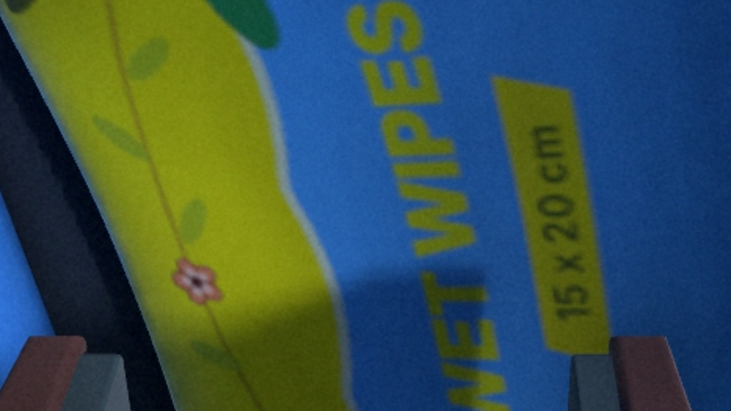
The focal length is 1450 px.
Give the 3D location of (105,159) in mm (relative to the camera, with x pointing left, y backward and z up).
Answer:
(25, -141, 4)

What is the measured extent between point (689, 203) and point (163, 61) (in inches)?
1.87

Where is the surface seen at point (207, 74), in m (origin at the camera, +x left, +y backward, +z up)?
(0.014, -0.129, 0.012)

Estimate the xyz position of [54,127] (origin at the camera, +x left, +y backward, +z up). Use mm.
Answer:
(33, -156, 8)

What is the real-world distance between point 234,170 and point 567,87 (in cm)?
3.3

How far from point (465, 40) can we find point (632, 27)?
0.54 inches

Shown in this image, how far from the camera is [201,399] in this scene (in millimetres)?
158

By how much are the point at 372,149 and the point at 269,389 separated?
35mm

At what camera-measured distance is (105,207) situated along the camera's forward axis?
0.481 ft

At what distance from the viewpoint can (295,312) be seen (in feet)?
0.473

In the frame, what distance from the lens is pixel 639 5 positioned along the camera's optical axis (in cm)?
11.3

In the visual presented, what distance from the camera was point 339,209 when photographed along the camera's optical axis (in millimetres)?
134

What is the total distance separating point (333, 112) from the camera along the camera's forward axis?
0.127m

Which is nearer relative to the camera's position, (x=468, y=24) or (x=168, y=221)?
(x=468, y=24)

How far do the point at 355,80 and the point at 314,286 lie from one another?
0.025m

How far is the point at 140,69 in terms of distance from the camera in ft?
0.430

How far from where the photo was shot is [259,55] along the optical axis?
12.6cm

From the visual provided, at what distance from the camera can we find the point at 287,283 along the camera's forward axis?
0.466 feet
